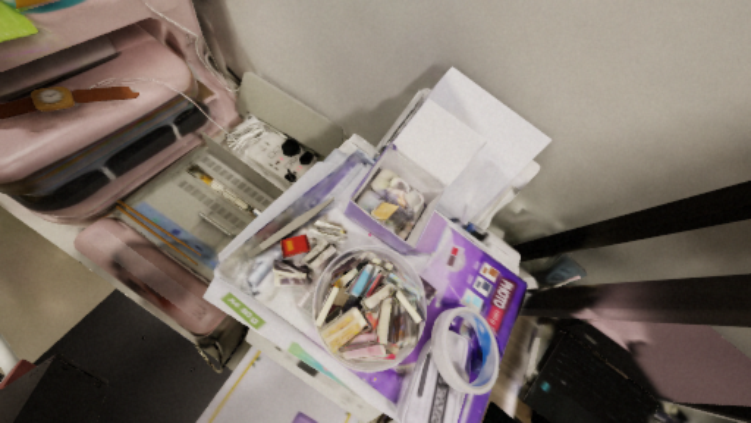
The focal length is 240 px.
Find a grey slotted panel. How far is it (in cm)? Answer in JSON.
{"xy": [188, 182], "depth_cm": 60.0}
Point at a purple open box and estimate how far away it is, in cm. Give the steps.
Location: (439, 150)
Endpoints: (374, 234), (454, 116)
Apparent size = sqrt((454 - 374)**2 + (234 - 116)**2) = 143 px
Physical size ~ 20.0 cm
Distance from the camera = focal length * physical size / apparent size = 240 * 20.0 / 143 = 33.6 cm
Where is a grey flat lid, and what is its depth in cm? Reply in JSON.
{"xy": [292, 115], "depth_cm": 66.9}
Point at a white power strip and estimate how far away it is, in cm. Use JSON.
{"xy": [267, 159], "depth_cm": 70.0}
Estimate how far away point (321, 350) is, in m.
0.27
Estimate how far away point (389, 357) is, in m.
0.23
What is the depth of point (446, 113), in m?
0.34
